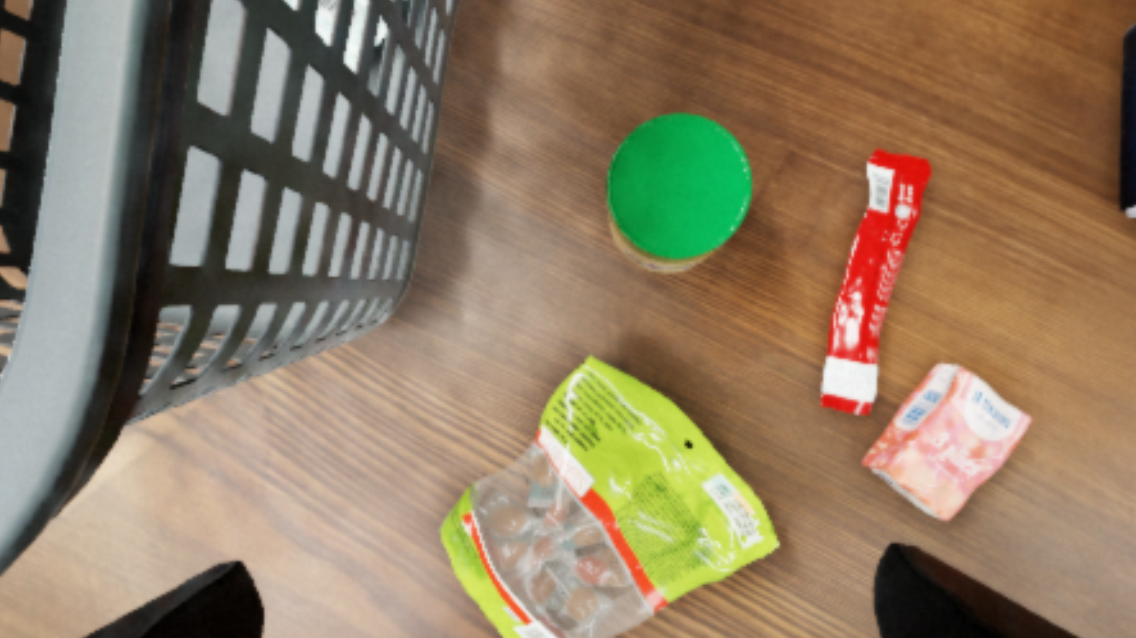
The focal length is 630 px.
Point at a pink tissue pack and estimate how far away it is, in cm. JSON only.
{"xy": [952, 444], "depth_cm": 33.6}
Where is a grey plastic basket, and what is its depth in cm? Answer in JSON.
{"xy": [208, 139], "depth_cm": 14.3}
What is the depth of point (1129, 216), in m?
0.34
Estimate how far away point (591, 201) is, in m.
0.37
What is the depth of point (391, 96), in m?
0.35
